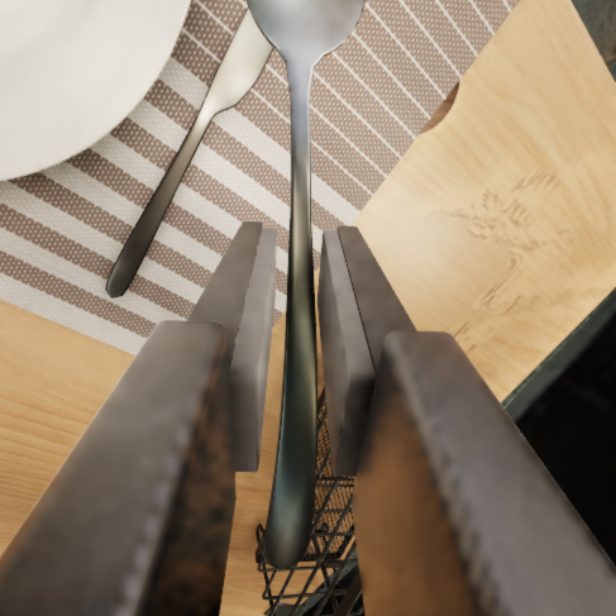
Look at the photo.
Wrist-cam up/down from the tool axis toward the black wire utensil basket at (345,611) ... down
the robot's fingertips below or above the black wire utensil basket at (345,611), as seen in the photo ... above
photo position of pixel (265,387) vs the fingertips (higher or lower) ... lower
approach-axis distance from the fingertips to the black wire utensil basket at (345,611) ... 0.7 centimetres
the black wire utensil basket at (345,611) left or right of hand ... right
